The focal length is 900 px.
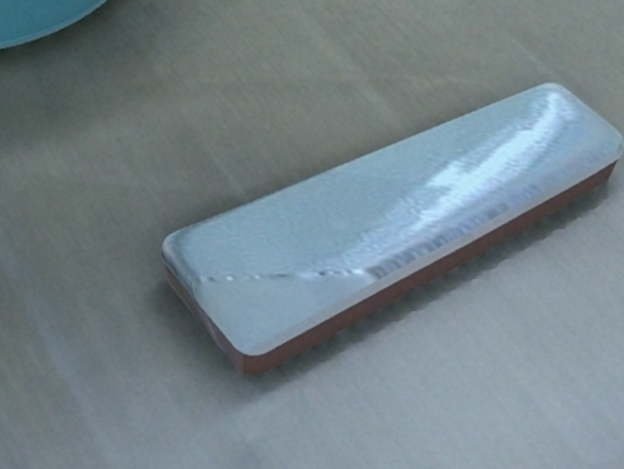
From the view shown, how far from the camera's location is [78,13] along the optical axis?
403 mm

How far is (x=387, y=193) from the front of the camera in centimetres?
33.4

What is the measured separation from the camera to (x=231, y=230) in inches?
12.51

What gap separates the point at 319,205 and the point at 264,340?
0.060 m

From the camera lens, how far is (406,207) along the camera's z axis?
13.02 inches

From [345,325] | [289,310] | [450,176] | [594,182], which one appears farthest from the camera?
[594,182]

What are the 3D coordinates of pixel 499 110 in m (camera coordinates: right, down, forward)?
(0.077, -0.051, 0.368)

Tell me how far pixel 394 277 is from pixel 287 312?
4.2 cm

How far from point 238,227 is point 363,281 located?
1.89 inches

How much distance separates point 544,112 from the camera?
36.9 centimetres

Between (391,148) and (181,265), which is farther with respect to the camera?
(391,148)

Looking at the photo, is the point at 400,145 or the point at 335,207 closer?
the point at 335,207

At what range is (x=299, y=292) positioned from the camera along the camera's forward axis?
30.3 centimetres

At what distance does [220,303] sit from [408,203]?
0.081 meters

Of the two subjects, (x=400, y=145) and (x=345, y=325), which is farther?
(x=400, y=145)

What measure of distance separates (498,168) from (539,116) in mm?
37

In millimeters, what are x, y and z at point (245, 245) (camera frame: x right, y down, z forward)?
(-23, 4, 314)

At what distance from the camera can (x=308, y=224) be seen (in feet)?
1.056

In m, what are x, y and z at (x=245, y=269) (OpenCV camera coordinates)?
(-0.023, 0.012, 0.307)

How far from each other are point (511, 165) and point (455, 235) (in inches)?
1.72

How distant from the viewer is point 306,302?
30.1cm

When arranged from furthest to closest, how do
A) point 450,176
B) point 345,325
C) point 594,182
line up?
point 594,182 > point 450,176 > point 345,325

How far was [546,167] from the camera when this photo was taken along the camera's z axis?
0.349 metres
